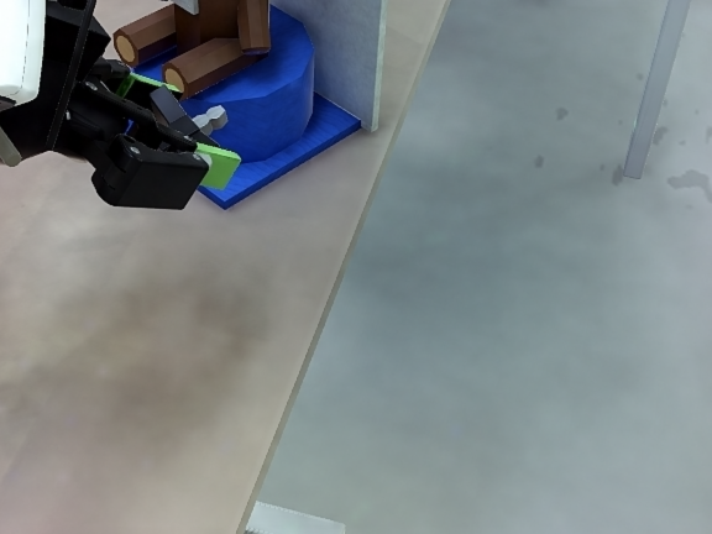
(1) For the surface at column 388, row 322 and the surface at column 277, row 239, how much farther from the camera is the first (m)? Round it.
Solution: 1.1
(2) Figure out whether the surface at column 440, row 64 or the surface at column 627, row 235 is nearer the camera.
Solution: surface at column 627, row 235
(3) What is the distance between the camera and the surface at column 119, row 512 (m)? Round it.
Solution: 0.6
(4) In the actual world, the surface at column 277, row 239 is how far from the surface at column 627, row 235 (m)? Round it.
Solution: 1.4
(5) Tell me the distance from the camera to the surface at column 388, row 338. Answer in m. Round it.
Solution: 1.9
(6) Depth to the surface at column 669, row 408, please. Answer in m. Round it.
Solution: 1.8
